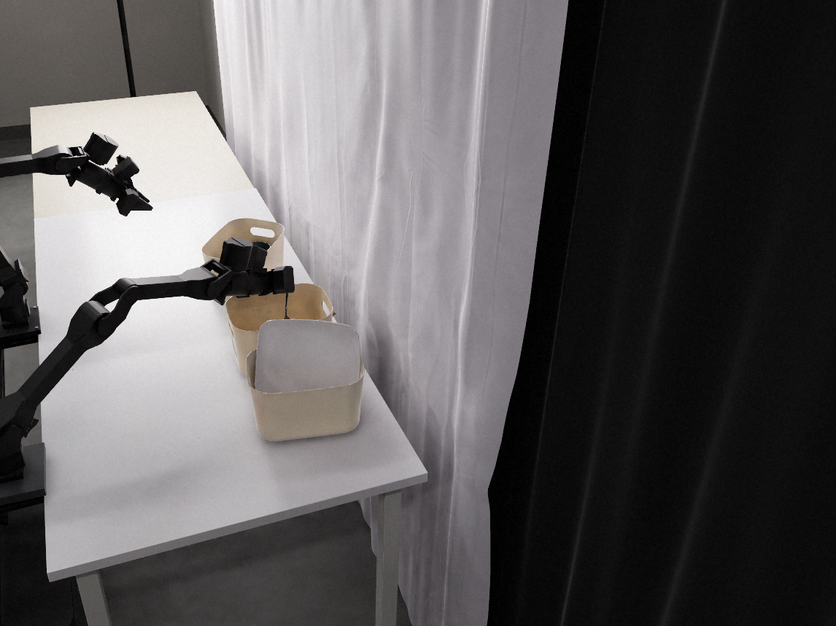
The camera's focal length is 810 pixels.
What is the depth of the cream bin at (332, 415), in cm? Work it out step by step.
Actual size ≈ 23.9 cm
Edge pixels: (250, 393), (361, 400)
Apparent size = √((361 - 250)² + (400 - 393)²) = 111 px
Depth = focal length × actual size / apparent size = 810 × 23.9 / 111 = 174.4 cm
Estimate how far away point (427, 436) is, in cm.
184.8
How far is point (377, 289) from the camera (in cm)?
199.1
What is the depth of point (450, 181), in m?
1.529
